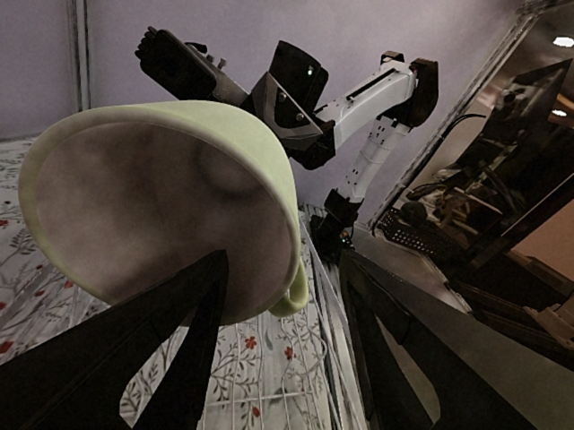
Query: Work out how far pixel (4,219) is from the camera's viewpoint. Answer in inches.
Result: 12.4 in
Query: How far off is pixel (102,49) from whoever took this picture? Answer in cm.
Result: 57.6 cm
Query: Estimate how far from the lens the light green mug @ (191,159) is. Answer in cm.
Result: 14.3 cm
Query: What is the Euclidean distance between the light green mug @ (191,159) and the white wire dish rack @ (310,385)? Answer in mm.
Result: 305 mm
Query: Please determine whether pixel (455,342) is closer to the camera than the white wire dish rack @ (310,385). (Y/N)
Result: Y
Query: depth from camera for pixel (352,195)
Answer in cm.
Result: 50.7 cm
